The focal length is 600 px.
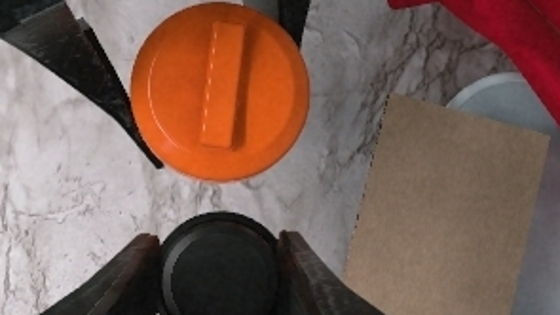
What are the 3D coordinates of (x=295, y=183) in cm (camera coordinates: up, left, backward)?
(-1.8, -0.9, -40.3)

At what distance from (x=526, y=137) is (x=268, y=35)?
0.623 feet

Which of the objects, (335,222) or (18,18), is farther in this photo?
(335,222)

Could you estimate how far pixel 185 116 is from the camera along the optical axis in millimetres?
211

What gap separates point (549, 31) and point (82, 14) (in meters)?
0.29

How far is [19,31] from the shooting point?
0.512 feet

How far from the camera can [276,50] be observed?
8.66 inches

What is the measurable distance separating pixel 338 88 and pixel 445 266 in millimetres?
147

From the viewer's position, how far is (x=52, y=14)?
0.16 metres

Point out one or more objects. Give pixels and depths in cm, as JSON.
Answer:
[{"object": "black container", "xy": [198, 274], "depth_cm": 12.1}, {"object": "orange container", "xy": [224, 111], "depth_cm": 20.8}]

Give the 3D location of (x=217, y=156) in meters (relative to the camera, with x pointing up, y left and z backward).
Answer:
(0.000, 0.022, -0.212)

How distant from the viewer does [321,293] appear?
10.2cm

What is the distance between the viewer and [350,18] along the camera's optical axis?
16.80 inches

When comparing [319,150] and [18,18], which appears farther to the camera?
[319,150]

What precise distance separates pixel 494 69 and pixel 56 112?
297 millimetres

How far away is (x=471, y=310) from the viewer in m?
0.33

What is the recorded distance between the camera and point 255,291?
12.1 centimetres
